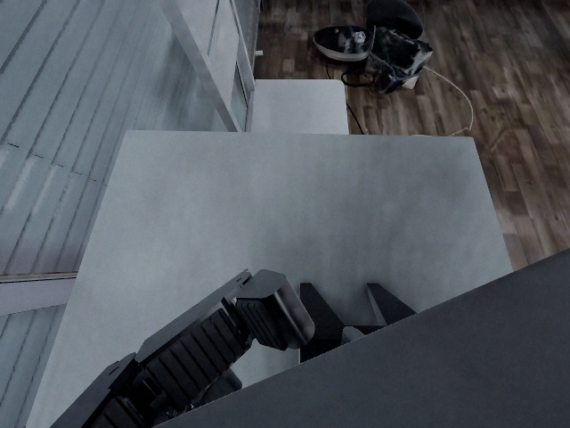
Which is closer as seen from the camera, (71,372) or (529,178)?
(71,372)

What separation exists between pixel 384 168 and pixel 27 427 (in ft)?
1.853

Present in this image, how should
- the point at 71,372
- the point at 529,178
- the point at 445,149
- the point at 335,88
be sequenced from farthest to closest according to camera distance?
the point at 529,178 → the point at 335,88 → the point at 445,149 → the point at 71,372

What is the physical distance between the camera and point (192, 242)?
255 mm

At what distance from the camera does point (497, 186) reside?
3.556 feet

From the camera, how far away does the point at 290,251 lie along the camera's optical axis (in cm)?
24.9

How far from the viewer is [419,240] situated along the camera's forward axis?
25.1cm

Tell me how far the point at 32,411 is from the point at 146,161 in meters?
0.338

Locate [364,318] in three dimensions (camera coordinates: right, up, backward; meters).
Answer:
(0.103, -0.136, -0.225)

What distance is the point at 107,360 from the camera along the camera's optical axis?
0.710 ft

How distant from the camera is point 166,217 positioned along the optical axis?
266 mm

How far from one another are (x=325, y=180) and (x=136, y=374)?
270 millimetres

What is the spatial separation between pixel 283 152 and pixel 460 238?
0.966 ft

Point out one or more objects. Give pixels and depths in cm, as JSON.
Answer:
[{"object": "dark oval container", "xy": [332, 55], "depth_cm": 127.6}]

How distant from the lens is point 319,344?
0.448 feet

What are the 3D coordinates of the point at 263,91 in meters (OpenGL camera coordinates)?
(-0.094, 0.529, -0.750)

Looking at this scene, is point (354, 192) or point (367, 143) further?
point (367, 143)

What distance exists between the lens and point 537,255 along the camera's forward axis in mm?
970
